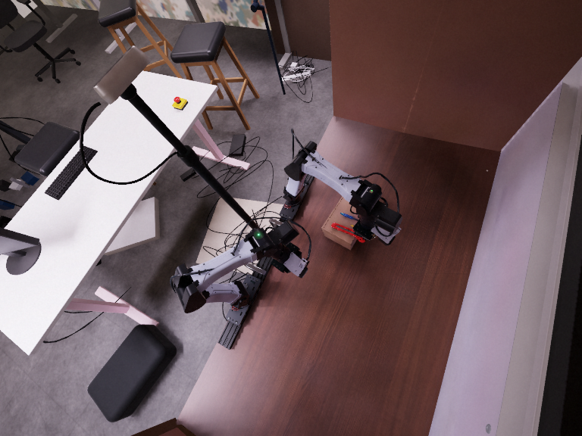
Q1. What's the camera depth reading for the point at (327, 282)?
Options: 1891 millimeters | 3320 millimeters | 5829 millimeters | 1077 millimeters
A1. 1077 millimeters

Q2. I need the actual distance from the point at (241, 200) to the point at (61, 213), not the on-screen one.
Options: 290 millimeters | 2276 millimeters | 1146 millimeters | 577 millimeters
A2. 1146 millimeters

Q3. Say the depth of the black cable at (168, 157).
Options: 508 millimeters | 723 millimeters
A3. 508 millimeters

Q4. Depth comparison between the point at (61, 213) and the point at (180, 390): which is farther?
Options: the point at (180, 390) | the point at (61, 213)
A4. the point at (180, 390)

Q5. the depth at the point at (241, 200)?
Options: 2183 millimeters | 3334 millimeters
A5. 2183 millimeters

